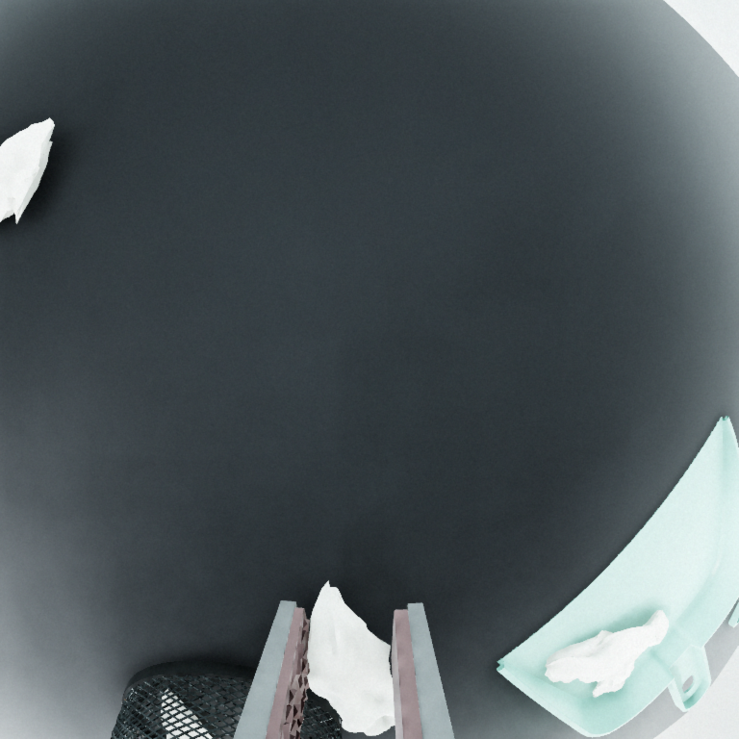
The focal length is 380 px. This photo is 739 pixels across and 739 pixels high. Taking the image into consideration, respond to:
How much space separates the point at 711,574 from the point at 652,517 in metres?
0.123

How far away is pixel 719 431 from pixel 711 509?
0.047 m

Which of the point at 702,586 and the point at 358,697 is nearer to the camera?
the point at 358,697

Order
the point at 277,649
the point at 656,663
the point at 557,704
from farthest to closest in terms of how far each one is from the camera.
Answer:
the point at 656,663, the point at 557,704, the point at 277,649

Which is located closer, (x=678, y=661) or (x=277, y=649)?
(x=277, y=649)

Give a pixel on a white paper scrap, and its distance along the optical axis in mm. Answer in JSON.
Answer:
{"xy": [358, 687], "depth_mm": 71}

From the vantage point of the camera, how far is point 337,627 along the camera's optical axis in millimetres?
68

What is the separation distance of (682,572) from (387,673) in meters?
0.180

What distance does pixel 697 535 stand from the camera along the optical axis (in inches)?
5.20

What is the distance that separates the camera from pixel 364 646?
0.238 ft

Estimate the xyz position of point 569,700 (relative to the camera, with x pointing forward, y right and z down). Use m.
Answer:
(0.124, 0.104, 0.173)

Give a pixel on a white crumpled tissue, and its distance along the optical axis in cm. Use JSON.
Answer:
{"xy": [580, 661], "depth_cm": 11.1}

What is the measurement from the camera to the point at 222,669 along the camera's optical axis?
0.086 metres

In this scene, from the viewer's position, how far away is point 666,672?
0.123 meters

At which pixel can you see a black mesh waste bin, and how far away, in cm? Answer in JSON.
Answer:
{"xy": [188, 682], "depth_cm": 7.7}

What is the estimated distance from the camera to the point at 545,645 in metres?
0.113

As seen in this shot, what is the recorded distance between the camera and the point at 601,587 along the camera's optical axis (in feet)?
0.381

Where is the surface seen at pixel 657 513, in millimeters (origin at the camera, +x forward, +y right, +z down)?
(120, 122, 61)

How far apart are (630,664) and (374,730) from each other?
14.4 centimetres

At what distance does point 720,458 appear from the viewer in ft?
0.423
